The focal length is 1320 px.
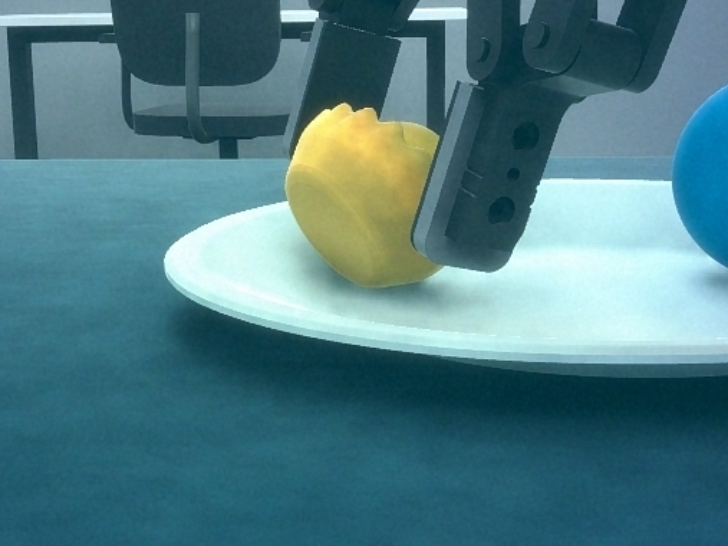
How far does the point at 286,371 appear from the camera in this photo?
25.7 centimetres

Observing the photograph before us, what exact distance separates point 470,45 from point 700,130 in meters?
0.072

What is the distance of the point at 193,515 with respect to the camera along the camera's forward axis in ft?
0.611

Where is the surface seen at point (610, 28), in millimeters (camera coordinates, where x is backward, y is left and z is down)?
(-248, -46, -46)

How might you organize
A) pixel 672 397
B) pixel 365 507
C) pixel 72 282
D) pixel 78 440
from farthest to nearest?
pixel 72 282, pixel 672 397, pixel 78 440, pixel 365 507

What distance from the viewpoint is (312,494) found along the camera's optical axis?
193 mm

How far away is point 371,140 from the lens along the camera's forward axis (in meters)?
0.296

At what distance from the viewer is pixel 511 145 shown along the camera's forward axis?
10.47 inches

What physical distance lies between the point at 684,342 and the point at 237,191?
0.994ft

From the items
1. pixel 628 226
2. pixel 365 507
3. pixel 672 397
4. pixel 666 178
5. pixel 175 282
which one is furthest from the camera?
pixel 666 178

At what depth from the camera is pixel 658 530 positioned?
180 millimetres

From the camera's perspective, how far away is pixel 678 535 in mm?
178

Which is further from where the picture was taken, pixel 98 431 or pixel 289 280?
pixel 289 280

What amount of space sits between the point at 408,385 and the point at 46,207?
0.250 meters

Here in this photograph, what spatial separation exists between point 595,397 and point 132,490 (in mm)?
88

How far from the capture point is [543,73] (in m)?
0.252

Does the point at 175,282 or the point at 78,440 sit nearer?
the point at 78,440

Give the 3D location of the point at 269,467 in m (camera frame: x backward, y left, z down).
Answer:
(-0.205, 0.015, 0.030)

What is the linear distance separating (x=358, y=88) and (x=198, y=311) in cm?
7.4

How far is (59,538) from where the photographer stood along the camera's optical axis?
178 mm

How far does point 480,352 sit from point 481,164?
0.064 m

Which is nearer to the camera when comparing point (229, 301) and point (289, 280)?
point (229, 301)

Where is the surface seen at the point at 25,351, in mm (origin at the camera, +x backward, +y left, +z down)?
(-273, 71, 16)
